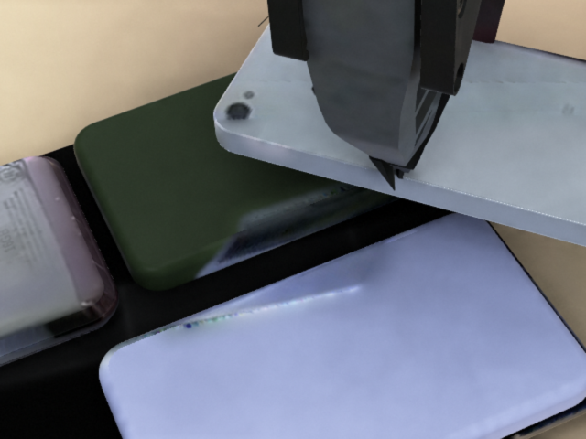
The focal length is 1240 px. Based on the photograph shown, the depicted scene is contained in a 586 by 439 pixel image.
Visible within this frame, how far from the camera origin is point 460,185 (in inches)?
12.22

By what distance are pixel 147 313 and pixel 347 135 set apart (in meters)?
0.089

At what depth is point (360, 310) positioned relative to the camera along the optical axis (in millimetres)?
324

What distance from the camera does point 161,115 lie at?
0.376 m

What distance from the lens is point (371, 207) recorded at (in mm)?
356

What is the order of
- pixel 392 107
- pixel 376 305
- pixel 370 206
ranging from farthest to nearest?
pixel 370 206 > pixel 376 305 > pixel 392 107

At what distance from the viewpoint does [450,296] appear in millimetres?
325

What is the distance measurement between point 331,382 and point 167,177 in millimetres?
86

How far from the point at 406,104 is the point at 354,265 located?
7.9 centimetres

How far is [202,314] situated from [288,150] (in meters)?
0.049

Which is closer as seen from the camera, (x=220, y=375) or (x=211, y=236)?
(x=220, y=375)

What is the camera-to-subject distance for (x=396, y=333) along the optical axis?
31.8 centimetres

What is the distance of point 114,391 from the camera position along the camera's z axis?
31.2cm

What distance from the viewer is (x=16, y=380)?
32.8 centimetres

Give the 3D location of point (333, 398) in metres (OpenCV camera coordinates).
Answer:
(0.010, 0.044, 0.307)

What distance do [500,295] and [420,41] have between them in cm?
10.5

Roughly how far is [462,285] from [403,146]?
0.060 meters

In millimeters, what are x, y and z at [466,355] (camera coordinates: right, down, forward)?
(44, 34, 312)

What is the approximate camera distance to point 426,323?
0.320 meters

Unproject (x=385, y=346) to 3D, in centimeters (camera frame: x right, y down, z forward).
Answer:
(2.3, 3.2, 31.6)

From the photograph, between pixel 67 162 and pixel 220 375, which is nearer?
pixel 220 375

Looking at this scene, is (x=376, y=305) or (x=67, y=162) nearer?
(x=376, y=305)

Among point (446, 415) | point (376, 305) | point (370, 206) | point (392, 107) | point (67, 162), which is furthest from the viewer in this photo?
point (67, 162)
